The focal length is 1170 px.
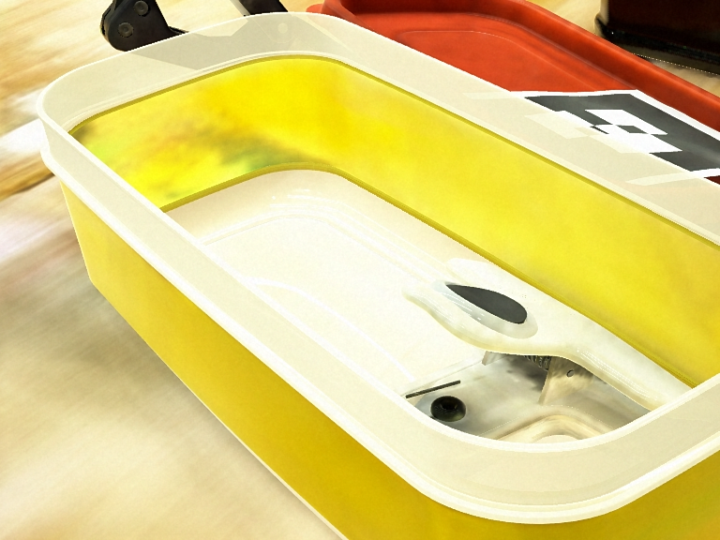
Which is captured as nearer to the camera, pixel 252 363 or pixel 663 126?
pixel 252 363

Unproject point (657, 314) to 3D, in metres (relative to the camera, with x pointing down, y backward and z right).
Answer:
(0.012, -0.310, 0.079)

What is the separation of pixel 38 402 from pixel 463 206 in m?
0.142

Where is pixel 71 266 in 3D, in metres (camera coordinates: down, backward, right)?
(-0.001, -0.409, -0.101)

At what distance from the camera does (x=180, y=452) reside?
12.68 inches

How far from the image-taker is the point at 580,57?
529 millimetres

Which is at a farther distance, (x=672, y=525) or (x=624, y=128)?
(x=624, y=128)

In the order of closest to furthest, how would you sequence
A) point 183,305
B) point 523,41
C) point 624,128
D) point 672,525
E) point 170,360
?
point 672,525 → point 183,305 → point 170,360 → point 624,128 → point 523,41

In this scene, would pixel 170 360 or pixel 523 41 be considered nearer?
pixel 170 360

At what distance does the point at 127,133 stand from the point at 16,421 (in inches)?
4.13

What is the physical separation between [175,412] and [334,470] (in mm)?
90

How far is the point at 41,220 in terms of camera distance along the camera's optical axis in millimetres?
438

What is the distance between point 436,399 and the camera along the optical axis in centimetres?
30.0

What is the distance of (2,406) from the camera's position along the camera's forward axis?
1.130 feet

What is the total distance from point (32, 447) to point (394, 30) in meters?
0.278

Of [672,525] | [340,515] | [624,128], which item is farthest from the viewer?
[624,128]

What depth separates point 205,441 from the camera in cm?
32.5

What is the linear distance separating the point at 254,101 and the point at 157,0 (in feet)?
0.826

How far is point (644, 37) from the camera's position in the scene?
1.720 feet

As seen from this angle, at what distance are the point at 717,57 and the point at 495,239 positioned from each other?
0.199 metres

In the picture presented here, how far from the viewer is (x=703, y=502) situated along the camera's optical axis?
0.795 feet

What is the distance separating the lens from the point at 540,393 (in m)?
0.306

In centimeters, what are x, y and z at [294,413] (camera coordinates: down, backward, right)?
(3.3, -26.6, -1.5)
